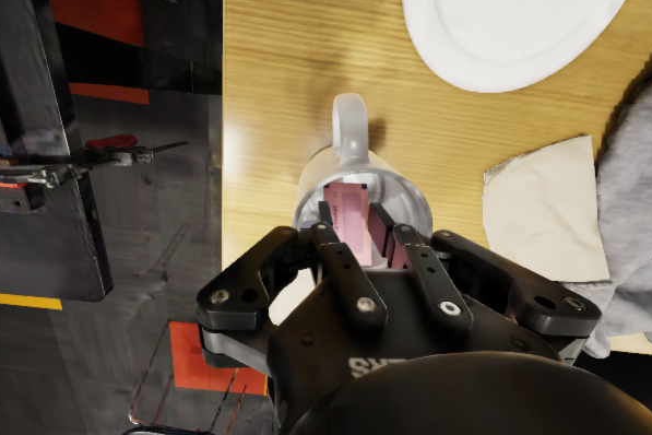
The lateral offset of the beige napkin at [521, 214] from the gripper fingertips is 8.3 inches to the right.
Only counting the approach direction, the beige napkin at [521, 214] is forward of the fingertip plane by 3.1 inches.
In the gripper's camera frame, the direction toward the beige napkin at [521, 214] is down.
